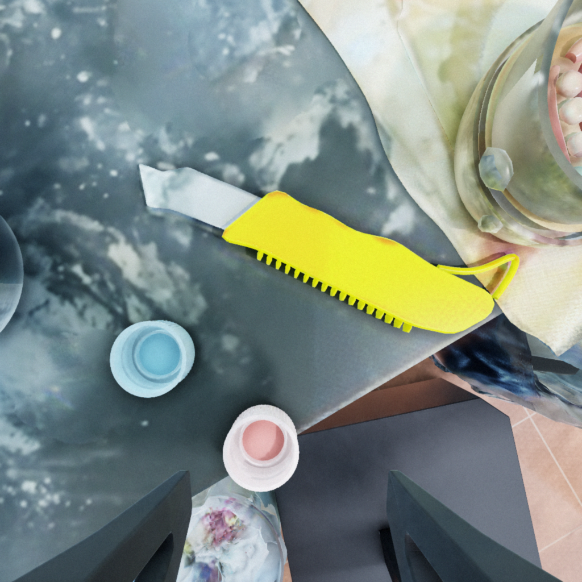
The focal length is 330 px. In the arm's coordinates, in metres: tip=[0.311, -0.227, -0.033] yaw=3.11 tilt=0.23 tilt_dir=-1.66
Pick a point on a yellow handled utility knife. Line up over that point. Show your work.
Yellow handled utility knife: at (346, 266)
Spot straight below the gripper: (288, 431)
Offset right in the picture ~ 0.026 m
Offset up in the picture ~ 0.069 m
Picture right, in the arm's axes = (cos(yaw), sin(yaw)) = (cos(3.11), sin(3.11)) = (-1.000, 0.032)
Picture up, in the arm's axes = (-sin(yaw), cos(yaw)) = (-0.032, -1.000)
Move = offset right * picture right + offset up * picture up = 0.026 * (-1.000, 0.032) + 0.069 * (-0.032, -1.000) = (-0.028, -0.068) m
Target = tip + move = (0.311, -0.227) + (-0.028, -0.068) = (0.283, -0.295) m
Distance to move = sqrt((-0.028)**2 + (-0.068)**2) = 0.074 m
Lined up before moving (within 0.02 m)? 0.074 >= 0.02, so no
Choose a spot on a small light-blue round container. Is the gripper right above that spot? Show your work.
Small light-blue round container: at (163, 356)
Spot straight below the gripper: (288, 431)
Offset right in the picture ~ -0.056 m
Offset up in the picture ~ 0.029 m
Picture right, in the arm's axes = (cos(yaw), sin(yaw)) = (cos(3.11), sin(3.11)) = (-1.000, 0.032)
Picture up, in the arm's axes = (-sin(yaw), cos(yaw)) = (-0.032, -1.000)
Move = offset right * picture right + offset up * picture up = -0.056 * (-1.000, 0.032) + 0.029 * (-0.032, -1.000) = (0.055, -0.031) m
Target = tip + move = (0.311, -0.227) + (0.055, -0.031) = (0.366, -0.258) m
Distance to move = sqrt(0.055**2 + (-0.031)**2) = 0.063 m
Lined up (within 0.02 m)? 0.063 >= 0.02, so no
